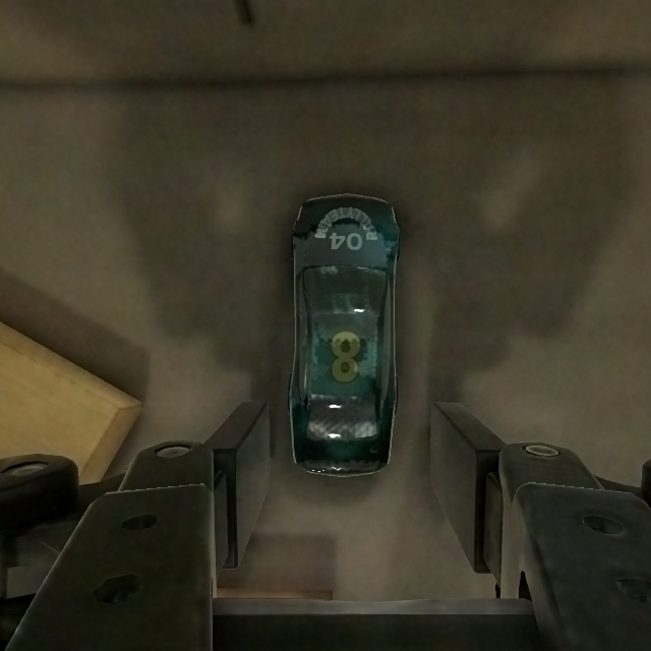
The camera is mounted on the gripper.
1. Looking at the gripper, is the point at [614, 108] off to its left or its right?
Right
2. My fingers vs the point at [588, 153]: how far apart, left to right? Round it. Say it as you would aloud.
Three inches to the right
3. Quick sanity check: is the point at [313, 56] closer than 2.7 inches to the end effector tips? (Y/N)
N
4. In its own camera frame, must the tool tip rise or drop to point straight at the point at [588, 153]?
Up
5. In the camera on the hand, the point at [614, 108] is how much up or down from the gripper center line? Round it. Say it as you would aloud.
Four inches up
